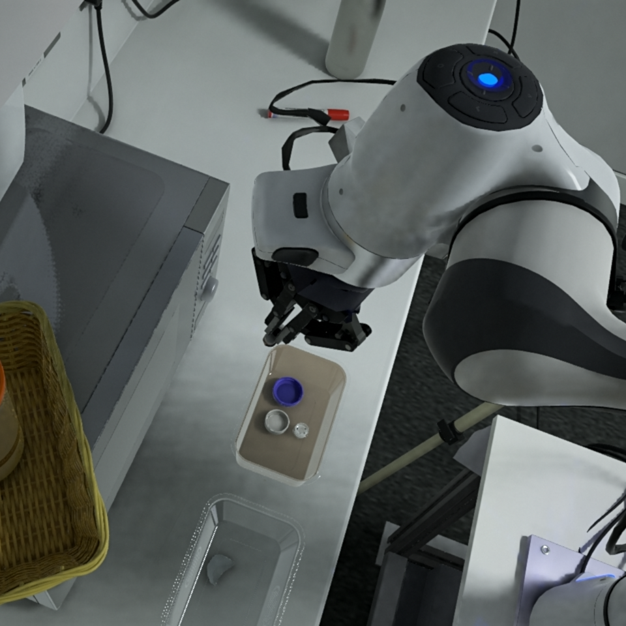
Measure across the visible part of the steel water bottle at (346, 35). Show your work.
Physical size ≈ 6.8 cm
Opposite edges: (332, 31), (372, 42)
Size in pixels = √((372 − 332)² + (42 − 31)²) = 41 px
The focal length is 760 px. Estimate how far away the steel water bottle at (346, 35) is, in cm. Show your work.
Distance = focal length × physical size / size in pixels = 760 × 6.8 / 41 = 126.0 cm
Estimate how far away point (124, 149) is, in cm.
82.7
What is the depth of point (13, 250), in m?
0.743
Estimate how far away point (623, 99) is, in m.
2.191
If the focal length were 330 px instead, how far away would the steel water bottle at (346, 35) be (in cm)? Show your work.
Distance = focal length × physical size / size in pixels = 330 × 6.8 / 41 = 54.7 cm
